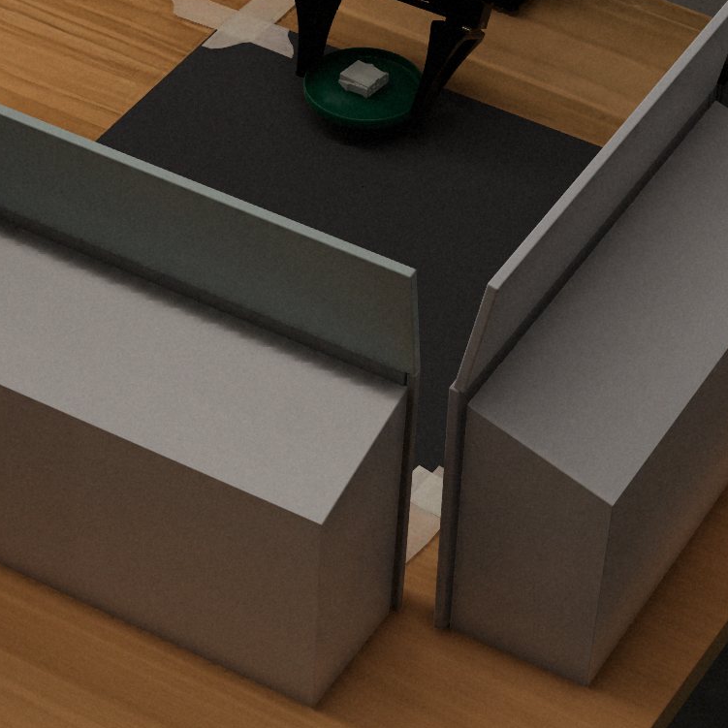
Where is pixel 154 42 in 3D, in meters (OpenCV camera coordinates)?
(-0.155, -0.238, 2.257)

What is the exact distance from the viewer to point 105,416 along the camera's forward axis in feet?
5.652

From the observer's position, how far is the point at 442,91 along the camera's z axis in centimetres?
222.5

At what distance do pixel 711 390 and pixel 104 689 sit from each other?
0.395 meters

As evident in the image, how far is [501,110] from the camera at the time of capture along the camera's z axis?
2.211 meters

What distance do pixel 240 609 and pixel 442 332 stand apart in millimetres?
340

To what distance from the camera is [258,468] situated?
1.693m

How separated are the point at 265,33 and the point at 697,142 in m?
0.476

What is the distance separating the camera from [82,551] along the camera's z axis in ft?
5.883

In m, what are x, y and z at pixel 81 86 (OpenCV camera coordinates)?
(-0.204, -0.201, 2.211)

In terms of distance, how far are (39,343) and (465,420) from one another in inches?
9.84

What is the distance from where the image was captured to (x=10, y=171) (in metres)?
1.767

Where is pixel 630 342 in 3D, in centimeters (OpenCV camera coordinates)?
(15.5, -1.2, 177.4)

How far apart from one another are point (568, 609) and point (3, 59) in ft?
2.323

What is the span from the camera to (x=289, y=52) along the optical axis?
7.387 feet

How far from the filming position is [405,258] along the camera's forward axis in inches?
81.85

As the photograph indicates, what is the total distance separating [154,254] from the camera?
1751 millimetres

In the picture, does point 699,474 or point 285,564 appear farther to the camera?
point 699,474

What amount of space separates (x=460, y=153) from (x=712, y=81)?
0.307m
